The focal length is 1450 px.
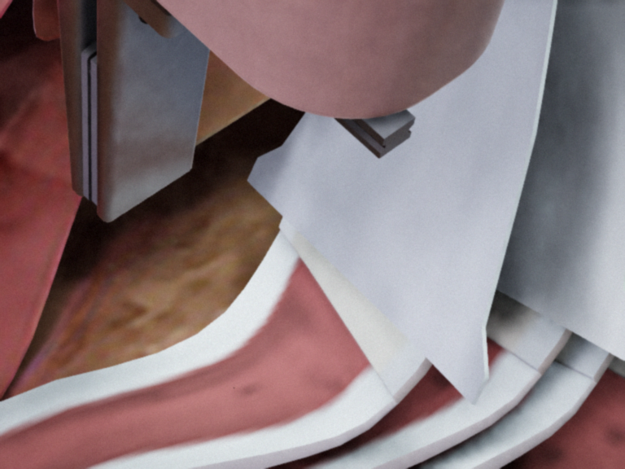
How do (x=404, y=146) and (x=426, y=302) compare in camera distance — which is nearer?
(x=426, y=302)

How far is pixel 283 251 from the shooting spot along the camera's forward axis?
36.6cm

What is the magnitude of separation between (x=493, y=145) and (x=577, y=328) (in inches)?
1.63

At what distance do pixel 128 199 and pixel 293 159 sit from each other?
0.062 metres

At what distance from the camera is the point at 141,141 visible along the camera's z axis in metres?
0.310

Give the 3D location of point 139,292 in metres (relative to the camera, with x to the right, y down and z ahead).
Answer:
(-0.046, 0.016, 0.387)

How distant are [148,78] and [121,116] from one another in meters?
0.010

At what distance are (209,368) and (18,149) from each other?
87 mm

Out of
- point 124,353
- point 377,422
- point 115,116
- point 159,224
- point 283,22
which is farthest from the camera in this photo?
point 159,224

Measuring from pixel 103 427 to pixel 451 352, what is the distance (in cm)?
8.4

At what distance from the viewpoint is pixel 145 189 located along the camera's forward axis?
329 mm

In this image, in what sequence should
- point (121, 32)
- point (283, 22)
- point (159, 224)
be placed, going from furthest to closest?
1. point (159, 224)
2. point (121, 32)
3. point (283, 22)

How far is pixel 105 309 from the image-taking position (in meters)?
0.385

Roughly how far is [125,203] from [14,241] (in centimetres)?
5.8

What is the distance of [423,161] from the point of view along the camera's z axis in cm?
32.0

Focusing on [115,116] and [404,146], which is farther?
[404,146]

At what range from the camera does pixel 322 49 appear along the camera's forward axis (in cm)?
20.9

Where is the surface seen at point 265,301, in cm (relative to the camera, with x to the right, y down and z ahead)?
(-1.1, 1.6, 35.6)

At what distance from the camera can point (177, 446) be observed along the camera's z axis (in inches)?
12.23

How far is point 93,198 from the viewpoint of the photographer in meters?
0.328

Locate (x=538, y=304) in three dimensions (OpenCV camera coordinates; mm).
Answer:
(48, 15, 310)

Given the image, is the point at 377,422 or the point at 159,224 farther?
the point at 159,224

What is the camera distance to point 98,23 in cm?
27.6
